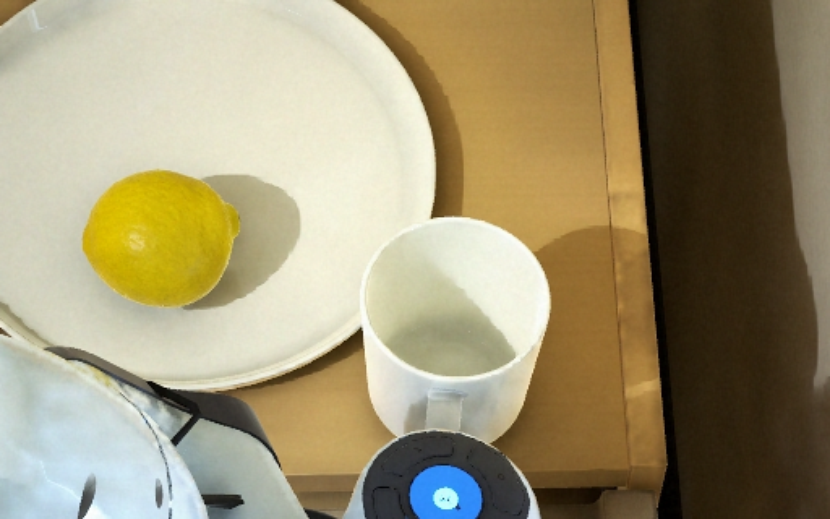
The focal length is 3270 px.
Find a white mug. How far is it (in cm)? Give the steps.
Location: (475, 344)
Edges: (361, 320), (542, 336)
Span in the image = √((542 - 361)² + (336 - 320)²) = 182 px
Actual span ≈ 8.7 cm
Depth = focal length × actual span / span in the image = 3270 × 8.7 / 182 = 156.3 cm
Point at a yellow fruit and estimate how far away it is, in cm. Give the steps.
Location: (188, 245)
Edges: (91, 214), (228, 262)
Span in the image = √((228 - 91)² + (262 - 214)²) = 145 px
Actual span ≈ 7.3 cm
Depth = focal length × actual span / span in the image = 3270 × 7.3 / 145 = 164.6 cm
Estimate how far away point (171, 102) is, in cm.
173.7
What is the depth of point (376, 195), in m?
1.71
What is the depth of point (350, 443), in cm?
164.6
